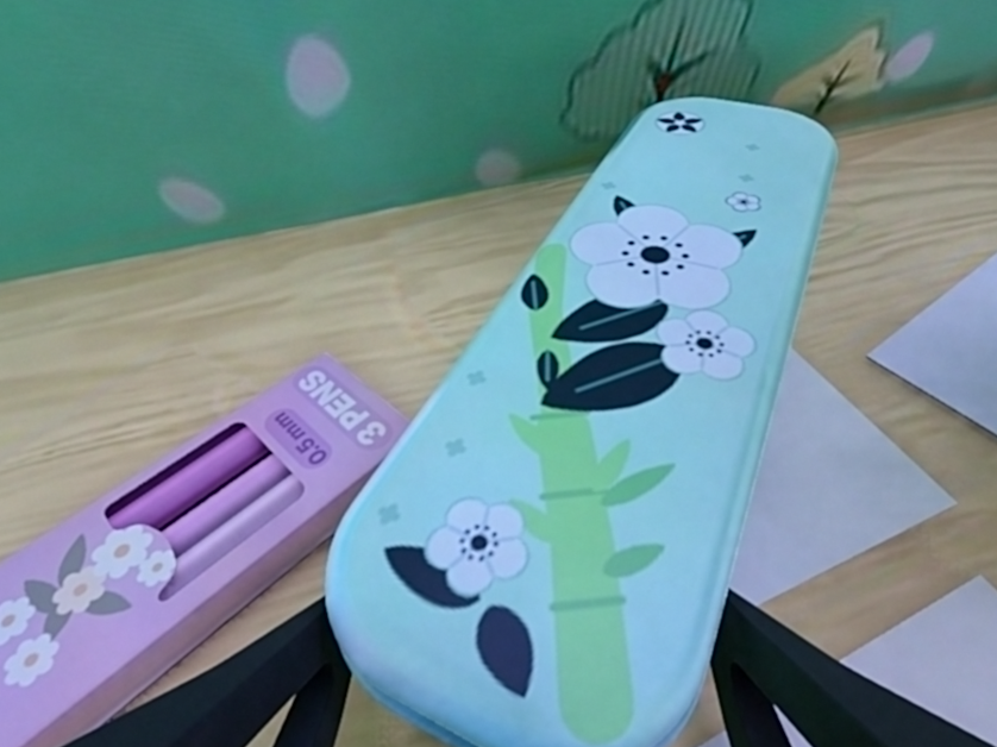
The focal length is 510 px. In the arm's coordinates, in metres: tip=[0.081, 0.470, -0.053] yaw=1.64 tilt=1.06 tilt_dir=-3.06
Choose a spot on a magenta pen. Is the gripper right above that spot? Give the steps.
Magenta pen: at (185, 489)
Where the gripper would land: (531, 623)
Gap right in the image ≈ -0.114 m
Gap up in the image ≈ 0.048 m
Image right, in the arm's axes = (cos(yaw), sin(yaw)) = (cos(1.64), sin(1.64)) = (-0.069, 0.998)
Image up, in the arm's axes = (-sin(yaw), cos(yaw)) = (-0.998, -0.069)
Move = gap right · image right + gap up · image up = -0.114 · (-0.069, 0.998) + 0.048 · (-0.998, -0.069) = (-0.040, -0.117) m
Target = tip + move = (0.081, 0.470) + (-0.040, -0.117) = (0.041, 0.353) m
Length of the move = √((-0.040)² + (-0.117)²) = 0.124 m
Lined up (within 0.02 m)? 0.124 ≥ 0.02, so no
